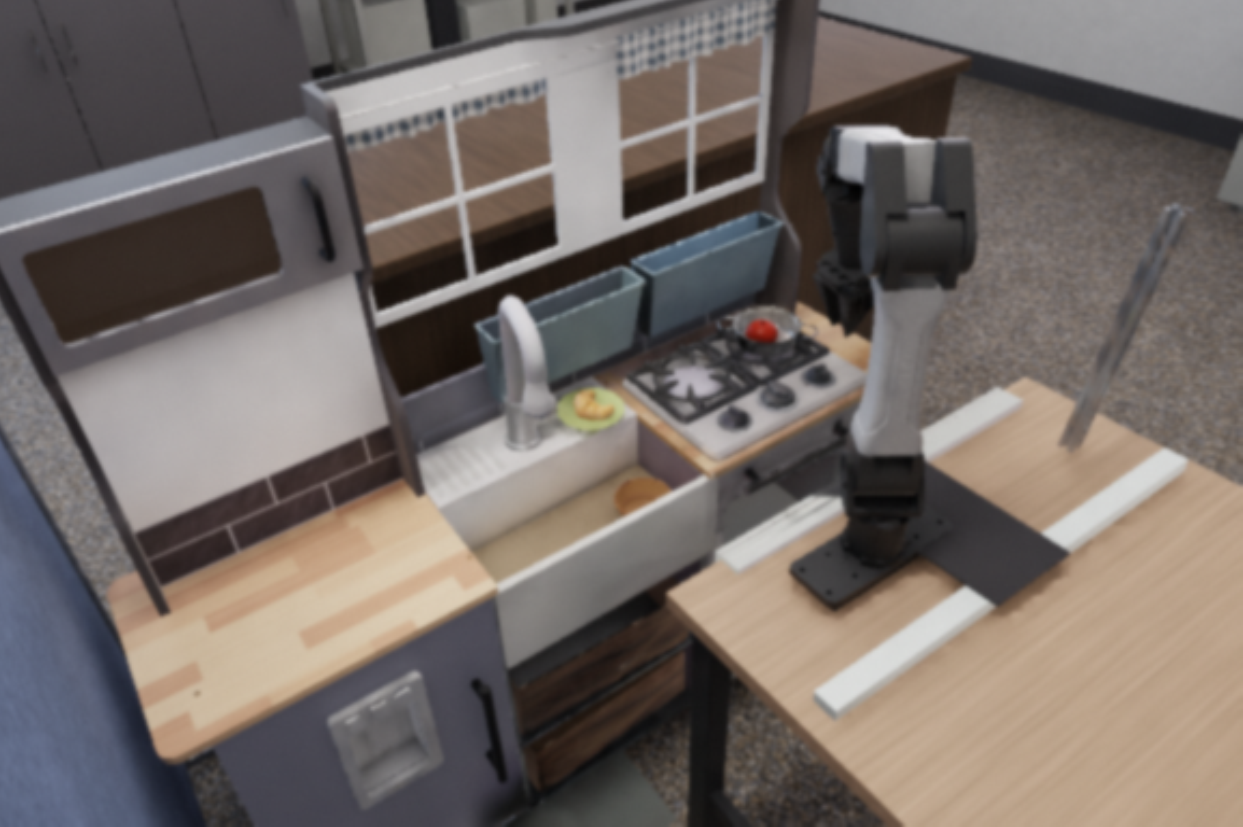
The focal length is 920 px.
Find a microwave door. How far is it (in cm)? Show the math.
Position in the image: (210, 255)
Endpoints: (19, 304), (348, 211)
Size in the image = sqrt((348 - 19)**2 + (304 - 211)**2) = 342 px
Actual size ~ 31.8 cm
Depth = focal length * actual size / size in the image = 920 * 31.8 / 342 = 85.5 cm
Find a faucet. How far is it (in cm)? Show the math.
Position in the image: (535, 386)
Endpoints: (514, 297), (532, 415)
Size in the image = sqrt((532 - 514)**2 + (415 - 297)**2) = 119 px
Actual size ~ 14.4 cm
Depth = focal length * actual size / size in the image = 920 * 14.4 / 119 = 111.3 cm
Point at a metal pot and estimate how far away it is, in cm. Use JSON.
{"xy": [785, 345], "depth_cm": 133.7}
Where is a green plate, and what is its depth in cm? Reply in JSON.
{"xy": [565, 403], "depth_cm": 133.3}
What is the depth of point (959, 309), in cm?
240.9
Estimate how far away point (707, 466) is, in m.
1.220
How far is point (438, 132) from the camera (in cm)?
162.4
